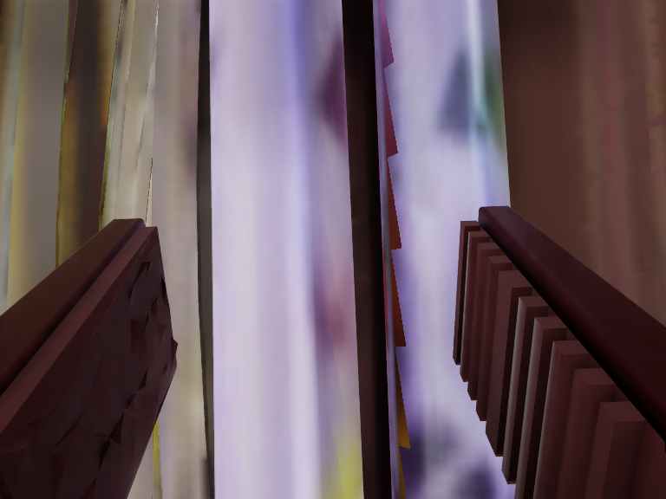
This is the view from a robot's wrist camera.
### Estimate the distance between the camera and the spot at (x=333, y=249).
about 113mm

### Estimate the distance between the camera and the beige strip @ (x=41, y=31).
about 136mm

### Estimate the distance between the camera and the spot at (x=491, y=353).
about 64mm

